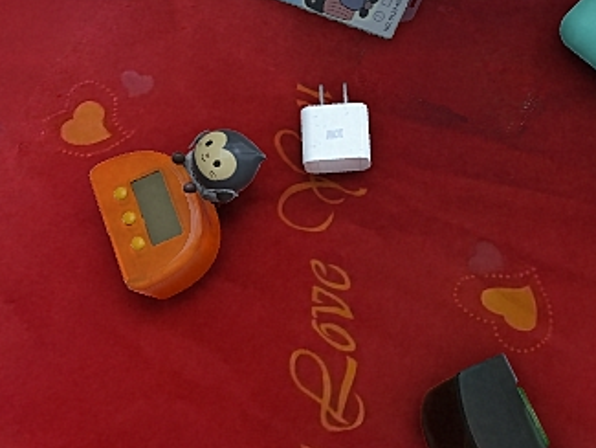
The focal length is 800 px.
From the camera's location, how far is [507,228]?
1.324 feet

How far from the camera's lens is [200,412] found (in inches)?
15.70

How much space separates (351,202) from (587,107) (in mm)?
137

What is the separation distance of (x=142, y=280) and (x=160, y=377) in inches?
2.24

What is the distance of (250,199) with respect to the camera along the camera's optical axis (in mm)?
425

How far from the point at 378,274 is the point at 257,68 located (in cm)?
13.4

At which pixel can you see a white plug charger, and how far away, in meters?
(331, 149), 0.404 meters

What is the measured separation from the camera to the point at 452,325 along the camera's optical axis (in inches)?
15.52

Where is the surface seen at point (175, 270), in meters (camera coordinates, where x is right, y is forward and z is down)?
(-0.058, 0.381, 0.022)

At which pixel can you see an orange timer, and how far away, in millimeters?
(158, 250), 382 millimeters

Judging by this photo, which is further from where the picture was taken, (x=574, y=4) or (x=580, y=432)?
(x=574, y=4)

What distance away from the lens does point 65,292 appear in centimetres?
42.4

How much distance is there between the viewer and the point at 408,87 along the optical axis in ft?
1.41

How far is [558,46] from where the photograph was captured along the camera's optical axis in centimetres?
42.6

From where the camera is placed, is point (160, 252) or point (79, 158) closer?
point (160, 252)

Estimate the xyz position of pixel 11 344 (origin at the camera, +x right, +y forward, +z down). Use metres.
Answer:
(-0.146, 0.420, 0.061)

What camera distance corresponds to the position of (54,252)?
16.94 inches

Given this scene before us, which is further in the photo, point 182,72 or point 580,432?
point 182,72

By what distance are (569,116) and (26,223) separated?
0.969ft
